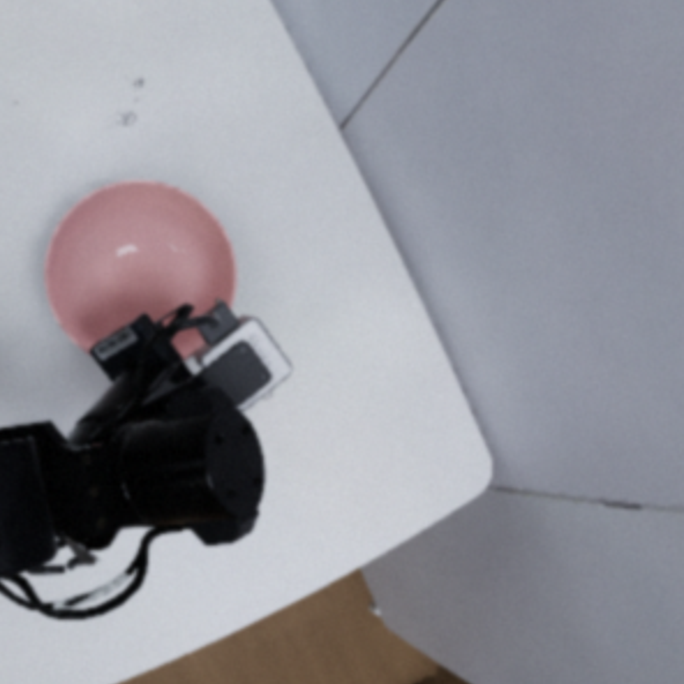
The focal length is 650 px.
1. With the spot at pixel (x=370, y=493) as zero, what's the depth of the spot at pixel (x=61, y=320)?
About -0.136 m.
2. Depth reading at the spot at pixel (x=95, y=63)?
About 0.544 m.
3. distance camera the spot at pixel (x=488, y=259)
About 0.510 m.
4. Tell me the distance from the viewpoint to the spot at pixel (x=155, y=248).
About 0.536 m.
